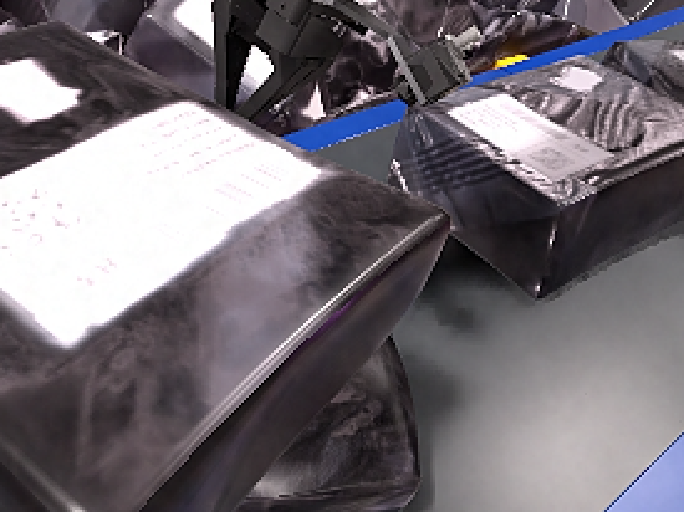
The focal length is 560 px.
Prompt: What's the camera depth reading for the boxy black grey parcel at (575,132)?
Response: around 664 mm

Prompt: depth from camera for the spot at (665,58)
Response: around 894 mm

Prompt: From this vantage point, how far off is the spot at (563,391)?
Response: around 557 mm

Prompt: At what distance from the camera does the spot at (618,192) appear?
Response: around 606 mm

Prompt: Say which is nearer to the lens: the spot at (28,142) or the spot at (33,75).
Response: the spot at (28,142)

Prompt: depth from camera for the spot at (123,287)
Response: around 202 mm

